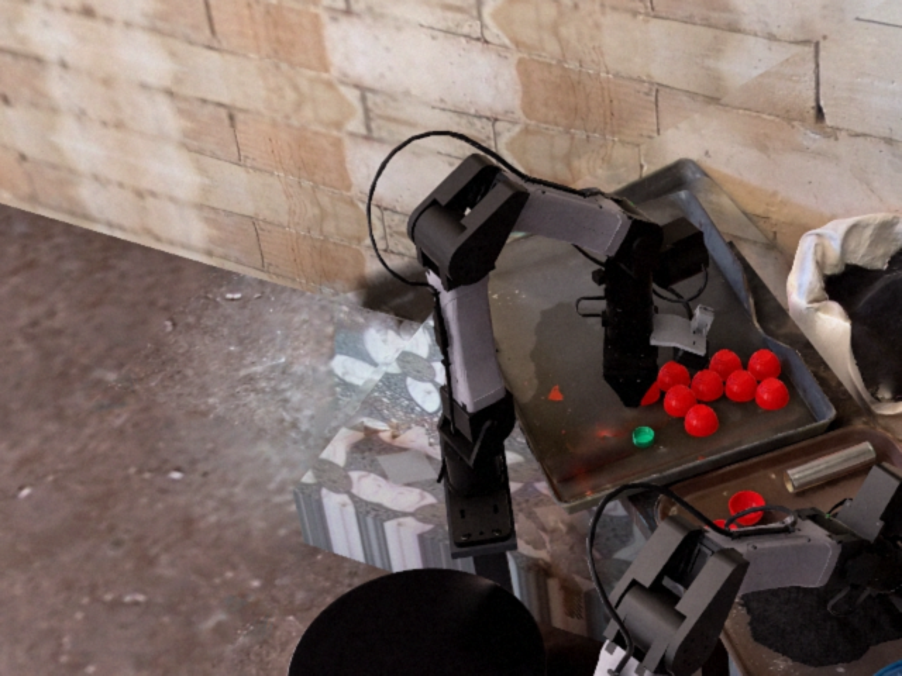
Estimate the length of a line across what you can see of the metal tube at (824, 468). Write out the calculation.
Physical span ≈ 11.3 cm
Opposite edges: (785, 483), (875, 451)
Apparent span = √((875 − 785)² + (483 − 451)²) = 96 px
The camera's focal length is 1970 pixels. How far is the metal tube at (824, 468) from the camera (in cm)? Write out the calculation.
Depth = focal length × physical span / apparent span = 1970 × 11.3 / 96 = 231.9 cm
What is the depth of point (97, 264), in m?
3.526
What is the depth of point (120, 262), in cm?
352.2
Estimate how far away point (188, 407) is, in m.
3.223
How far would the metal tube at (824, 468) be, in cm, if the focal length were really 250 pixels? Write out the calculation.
Depth = focal length × physical span / apparent span = 250 × 11.3 / 96 = 29.4 cm
